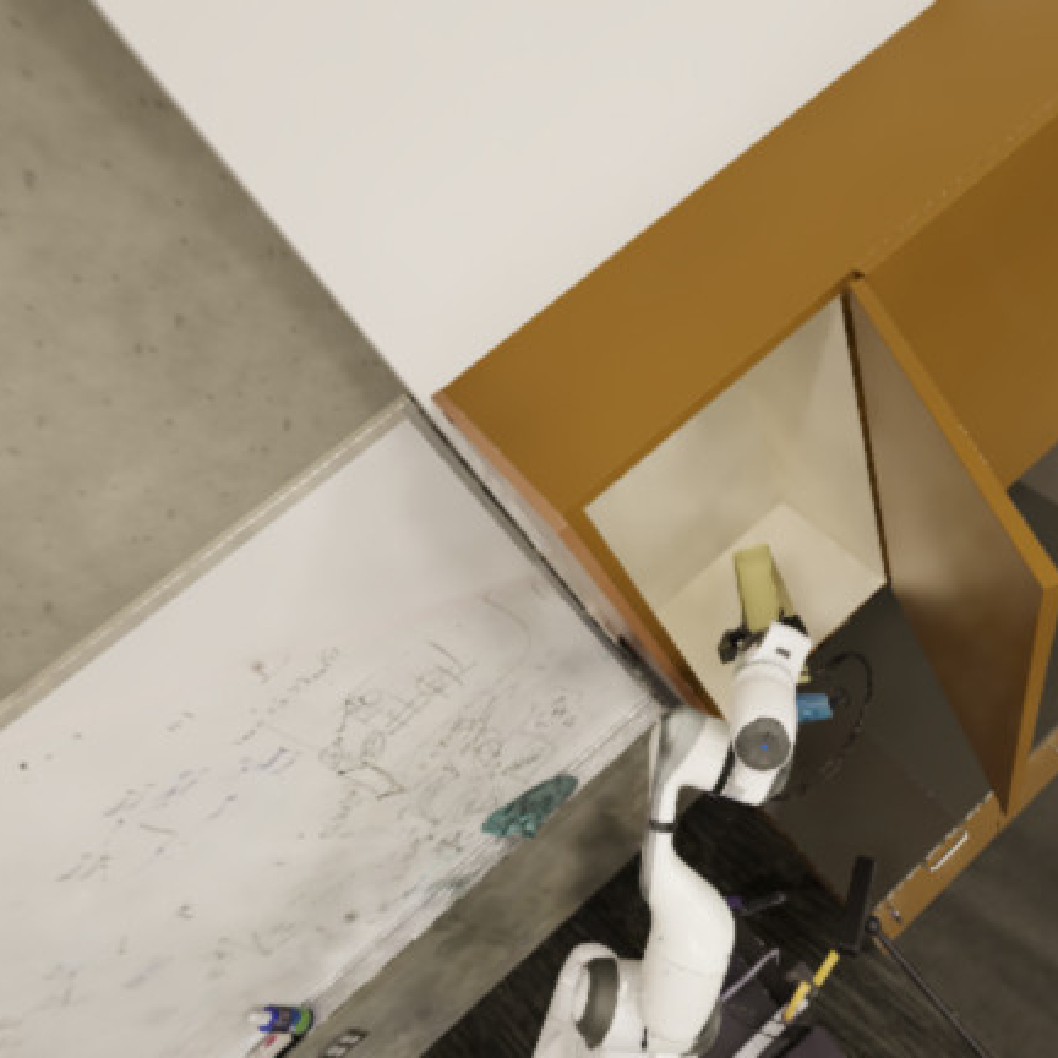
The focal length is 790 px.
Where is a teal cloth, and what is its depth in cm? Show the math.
Location: (513, 819)
Opposite edges: (498, 834), (577, 784)
Apparent size = √((577 - 498)² + (834 - 784)²) = 93 px
Real size ≈ 23.4 cm
Depth = focal length · real size / apparent size = 790 · 23.4 / 93 = 198.8 cm
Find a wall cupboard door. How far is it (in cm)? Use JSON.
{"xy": [944, 547], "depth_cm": 97.7}
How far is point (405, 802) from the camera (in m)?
1.786
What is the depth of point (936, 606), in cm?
117.0
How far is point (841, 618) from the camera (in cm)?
153.3
